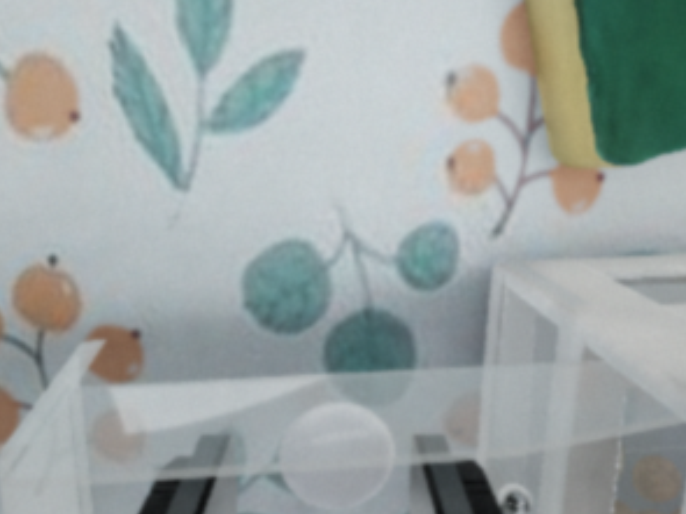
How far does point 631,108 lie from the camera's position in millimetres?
204

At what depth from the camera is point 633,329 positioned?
6.58 inches

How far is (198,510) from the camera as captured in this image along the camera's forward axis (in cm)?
12.1

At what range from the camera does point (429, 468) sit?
0.136m

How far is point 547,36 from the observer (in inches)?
8.53

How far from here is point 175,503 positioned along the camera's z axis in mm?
123

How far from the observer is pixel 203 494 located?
0.415 feet

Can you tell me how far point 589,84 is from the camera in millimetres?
204

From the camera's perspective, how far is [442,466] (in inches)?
5.40
